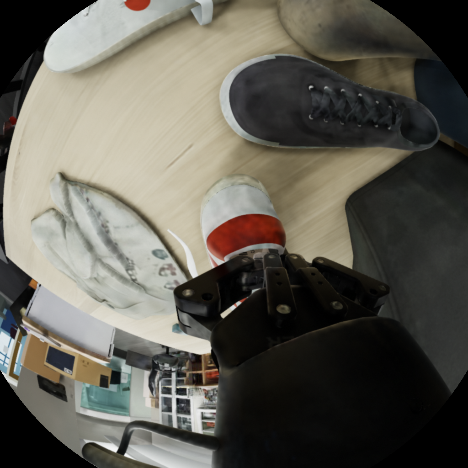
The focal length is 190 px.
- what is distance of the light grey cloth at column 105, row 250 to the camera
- 20.5 centimeters.
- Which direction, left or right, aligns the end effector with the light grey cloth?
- Left.
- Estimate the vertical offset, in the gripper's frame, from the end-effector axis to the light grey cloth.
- 2.0 centimeters down.
